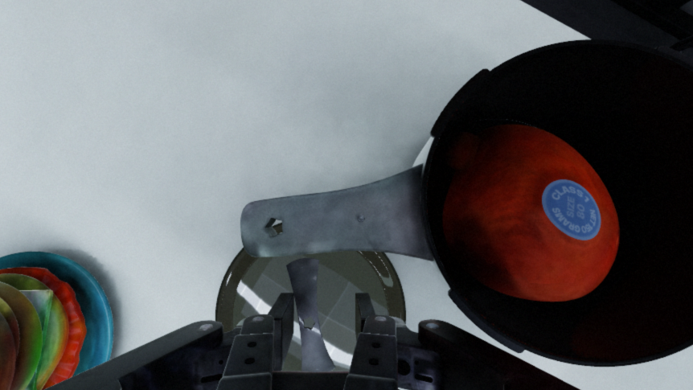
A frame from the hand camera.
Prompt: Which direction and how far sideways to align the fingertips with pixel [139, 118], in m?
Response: left: 0.121

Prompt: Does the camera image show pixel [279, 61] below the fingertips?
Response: no

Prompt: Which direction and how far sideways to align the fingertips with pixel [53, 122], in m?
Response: left: 0.176

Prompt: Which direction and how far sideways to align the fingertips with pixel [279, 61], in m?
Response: left: 0.032

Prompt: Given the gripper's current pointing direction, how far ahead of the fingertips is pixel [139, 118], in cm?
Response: 3.2

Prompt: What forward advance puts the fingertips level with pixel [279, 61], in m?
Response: 0.038

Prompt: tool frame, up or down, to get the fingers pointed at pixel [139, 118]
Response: up

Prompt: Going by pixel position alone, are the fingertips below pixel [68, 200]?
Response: yes

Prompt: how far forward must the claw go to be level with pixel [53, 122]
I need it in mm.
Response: 31

